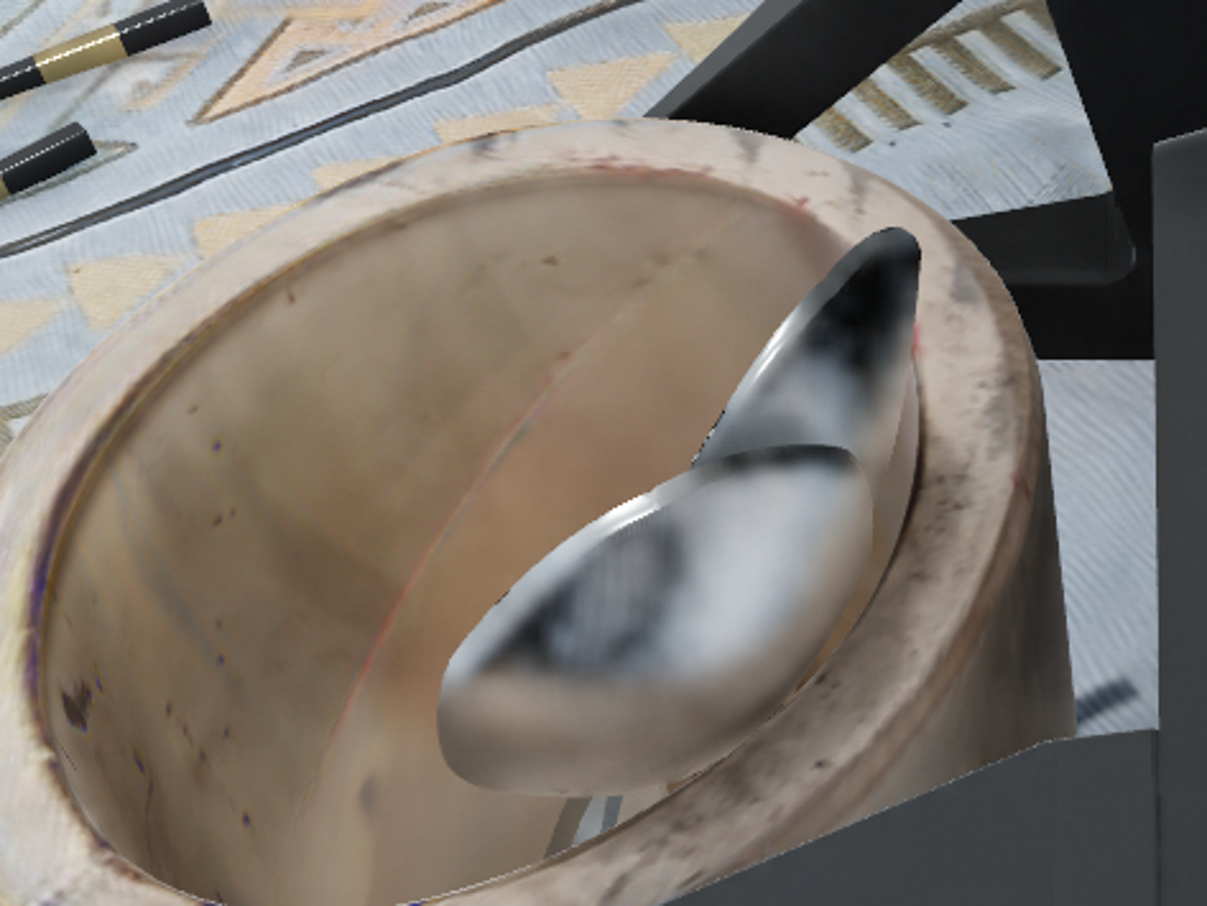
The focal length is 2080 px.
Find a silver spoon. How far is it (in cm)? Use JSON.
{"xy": [677, 649], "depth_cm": 13.2}
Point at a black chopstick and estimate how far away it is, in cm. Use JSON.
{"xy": [88, 52], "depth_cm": 47.7}
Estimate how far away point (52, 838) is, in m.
0.155
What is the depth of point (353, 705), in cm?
22.5
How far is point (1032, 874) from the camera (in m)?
0.098
